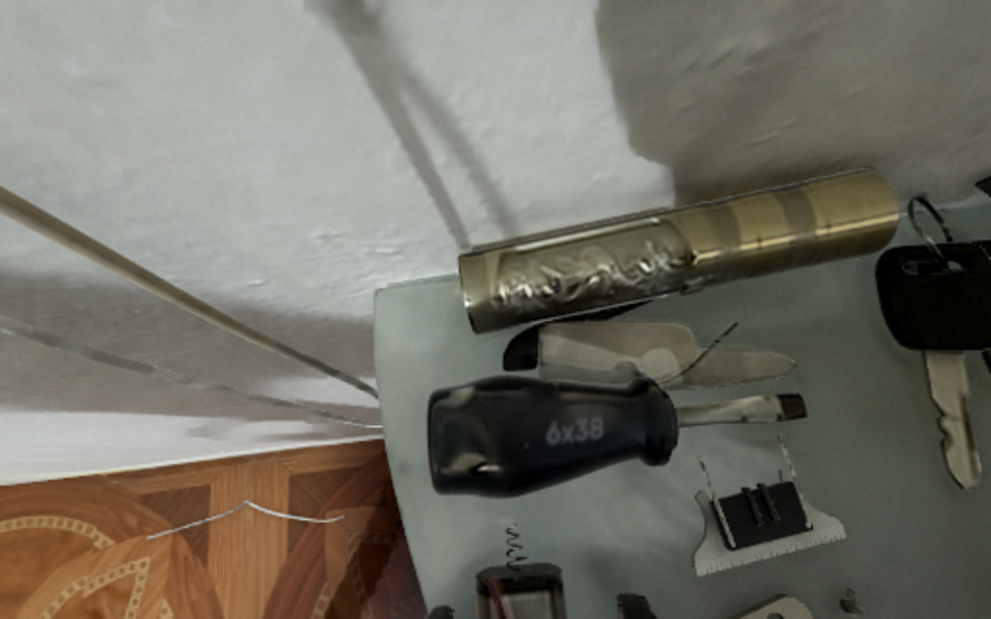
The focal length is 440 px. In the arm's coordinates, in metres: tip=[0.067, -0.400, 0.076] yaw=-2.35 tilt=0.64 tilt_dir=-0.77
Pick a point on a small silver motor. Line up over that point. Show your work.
Small silver motor: at (506, 592)
Spot straight below the gripper: (535, 610)
Error right in the picture ≈ -0.006 m
Error up in the picture ≈ 0.003 m
Picture right, in the arm's axes = (cos(yaw), sin(yaw)) = (cos(-2.35), sin(-2.35)) = (-0.703, -0.711)
Picture up, in the arm's axes = (-sin(yaw), cos(yaw)) = (0.711, -0.703)
Move = error right * picture right + error up * picture up = -0.006 * (-0.703, -0.711) + 0.003 * (0.711, -0.703) = (0.006, 0.002) m
Goal = tip + move = (0.067, -0.400) + (0.006, 0.002) = (0.073, -0.398) m
Distance to move = sqrt(0.006^2 + 0.002^2) = 0.006 m
Lined up to begin with (within 0.02 m)? 0.006 < 0.02, so yes
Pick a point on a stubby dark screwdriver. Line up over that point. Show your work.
Stubby dark screwdriver: at (519, 426)
Spot straight below the gripper: (535, 610)
Error right in the picture ≈ 0.000 m
Error up in the picture ≈ 0.036 m
Picture right, in the arm's axes = (cos(yaw), sin(yaw)) = (cos(-2.35), sin(-2.35)) = (-0.703, -0.711)
Picture up, in the arm's axes = (-sin(yaw), cos(yaw)) = (0.711, -0.703)
Move = error right * picture right + error up * picture up = 0.000 * (-0.703, -0.711) + 0.036 * (0.711, -0.703) = (0.026, -0.025) m
Goal = tip + move = (0.067, -0.400) + (0.026, -0.025) = (0.093, -0.425) m
Distance to move = sqrt(0.026^2 + (-0.025)^2) = 0.036 m
Lined up to begin with (within 0.02 m)? 0.036 >= 0.02, so no
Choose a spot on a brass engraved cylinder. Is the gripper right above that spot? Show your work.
Brass engraved cylinder: at (707, 231)
Spot straight below the gripper: (535, 610)
Error right in the picture ≈ 0.050 m
Error up in the picture ≈ 0.079 m
Picture right, in the arm's axes = (cos(yaw), sin(yaw)) = (cos(-2.35), sin(-2.35)) = (-0.703, -0.711)
Picture up, in the arm's axes = (-sin(yaw), cos(yaw)) = (0.711, -0.703)
Move = error right * picture right + error up * picture up = 0.050 * (-0.703, -0.711) + 0.079 * (0.711, -0.703) = (0.021, -0.091) m
Goal = tip + move = (0.067, -0.400) + (0.021, -0.091) = (0.088, -0.491) m
Distance to move = sqrt(0.021^2 + (-0.091)^2) = 0.093 m
Lined up (within 0.02 m)? 0.093 >= 0.02, so no
